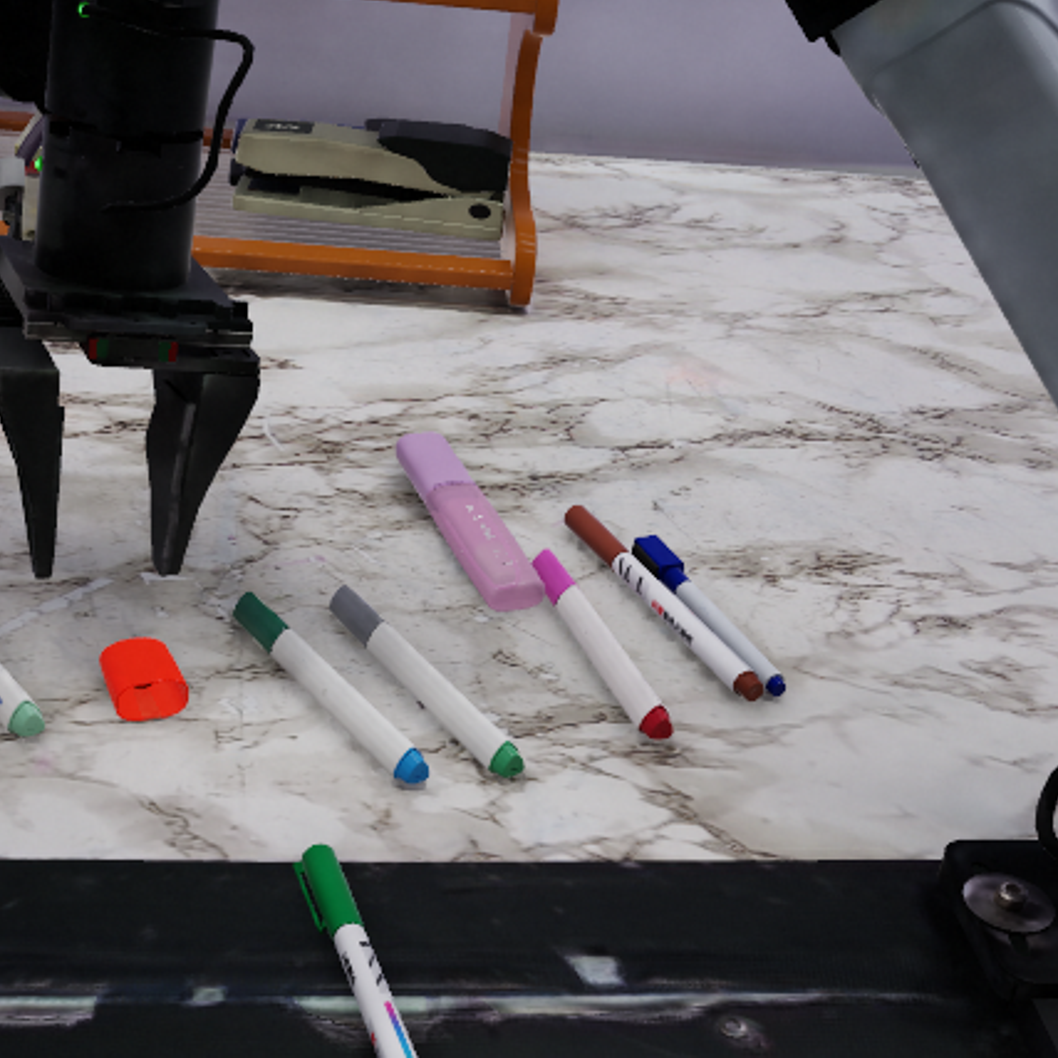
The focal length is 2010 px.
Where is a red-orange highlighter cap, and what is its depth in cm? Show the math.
Location: (139, 690)
Opposite edges: (131, 639), (158, 718)
Apparent size = √((158 - 131)² + (718 - 639)²) = 83 px
Actual size ≈ 3.2 cm
Depth = focal length · actual size / apparent size = 2010 · 3.2 / 83 = 77.5 cm
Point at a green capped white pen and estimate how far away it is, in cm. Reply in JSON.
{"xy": [333, 692], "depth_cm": 73.4}
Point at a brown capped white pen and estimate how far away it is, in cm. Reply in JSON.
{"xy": [707, 642], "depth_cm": 79.0}
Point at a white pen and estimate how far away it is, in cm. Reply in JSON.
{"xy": [504, 751], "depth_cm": 71.2}
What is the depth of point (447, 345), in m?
1.030
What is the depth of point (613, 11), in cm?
129.8
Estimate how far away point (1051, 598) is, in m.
0.870
